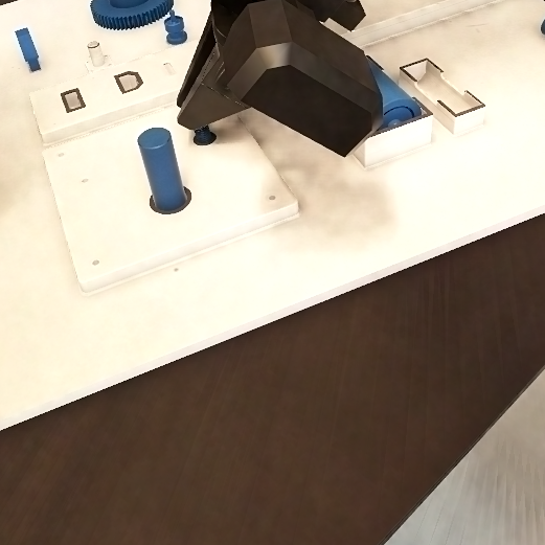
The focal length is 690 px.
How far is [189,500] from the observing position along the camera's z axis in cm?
26.0

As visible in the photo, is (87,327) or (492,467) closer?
(87,327)

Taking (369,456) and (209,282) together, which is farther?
(209,282)

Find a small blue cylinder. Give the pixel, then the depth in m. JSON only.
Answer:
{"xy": [168, 173], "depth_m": 0.320}

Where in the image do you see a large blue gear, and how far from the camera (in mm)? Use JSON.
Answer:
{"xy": [157, 2], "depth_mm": 480}

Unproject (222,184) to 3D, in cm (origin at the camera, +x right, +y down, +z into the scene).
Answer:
(-2.6, -4.5, 34.6)

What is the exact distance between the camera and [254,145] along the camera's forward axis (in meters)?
0.36

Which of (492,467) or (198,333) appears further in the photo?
(492,467)

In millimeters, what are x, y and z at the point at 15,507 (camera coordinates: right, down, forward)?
(-96, 87, 263)

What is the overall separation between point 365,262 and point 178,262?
8.7cm

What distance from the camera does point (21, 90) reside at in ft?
1.44

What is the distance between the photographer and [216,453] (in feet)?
0.89

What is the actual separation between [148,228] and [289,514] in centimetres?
14.5

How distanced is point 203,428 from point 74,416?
0.177 feet

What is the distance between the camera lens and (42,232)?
1.140ft

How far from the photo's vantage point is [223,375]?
0.960 ft

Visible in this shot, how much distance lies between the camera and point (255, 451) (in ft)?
0.89

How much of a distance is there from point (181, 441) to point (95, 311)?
0.245 feet

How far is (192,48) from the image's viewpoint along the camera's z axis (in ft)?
1.43
